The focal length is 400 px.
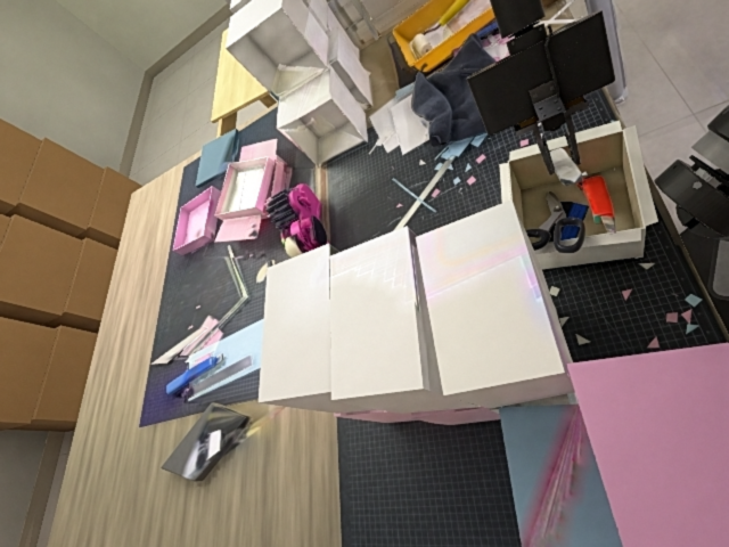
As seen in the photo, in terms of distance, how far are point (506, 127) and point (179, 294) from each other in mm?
1027

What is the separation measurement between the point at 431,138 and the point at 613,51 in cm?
103.8

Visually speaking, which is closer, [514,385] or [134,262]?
[514,385]

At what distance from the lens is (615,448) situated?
0.27m

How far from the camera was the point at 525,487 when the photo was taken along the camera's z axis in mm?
414

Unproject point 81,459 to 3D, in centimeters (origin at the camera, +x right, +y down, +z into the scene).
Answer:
(-81.4, 53.6, 113.9)

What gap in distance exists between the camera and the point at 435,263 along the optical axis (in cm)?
39.0

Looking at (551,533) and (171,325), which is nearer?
(551,533)

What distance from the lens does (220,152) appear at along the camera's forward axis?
4.336 ft

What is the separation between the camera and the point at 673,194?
24.4cm

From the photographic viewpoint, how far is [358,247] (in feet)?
1.47

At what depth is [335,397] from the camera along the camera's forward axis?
1.290 ft

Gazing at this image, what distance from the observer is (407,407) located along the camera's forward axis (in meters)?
0.46

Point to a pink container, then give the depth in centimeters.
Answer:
(251,202), 107.5 centimeters

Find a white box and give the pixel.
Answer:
(489, 323)

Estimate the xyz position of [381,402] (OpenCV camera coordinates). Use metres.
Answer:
(0.017, 0.136, 0.416)

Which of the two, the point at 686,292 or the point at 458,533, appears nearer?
the point at 686,292

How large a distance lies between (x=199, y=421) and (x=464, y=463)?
0.62m

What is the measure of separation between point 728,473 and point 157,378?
3.826ft
